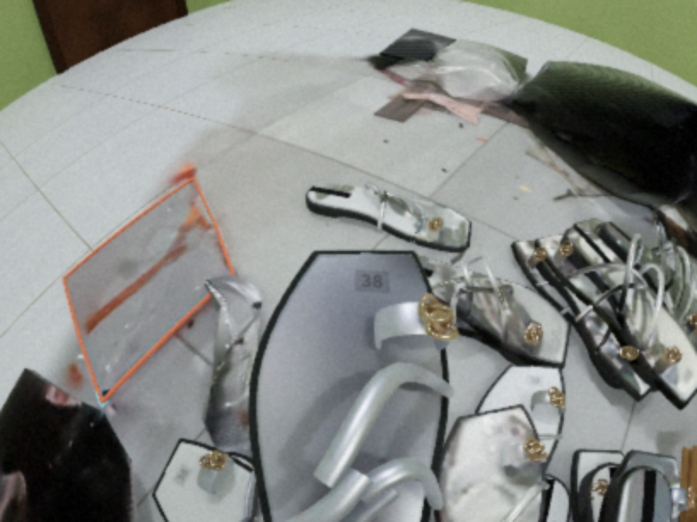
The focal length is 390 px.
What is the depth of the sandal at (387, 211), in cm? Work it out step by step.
Actual size ≈ 24.5 cm
Edge pixels: (310, 188), (470, 237)
Apparent size = √((470 - 310)² + (237 - 188)²) = 167 px
Distance = focal length × actual size / apparent size = 390 × 24.5 / 167 = 57.2 cm
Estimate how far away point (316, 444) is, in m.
0.149
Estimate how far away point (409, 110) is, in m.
0.764
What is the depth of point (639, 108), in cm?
48.0
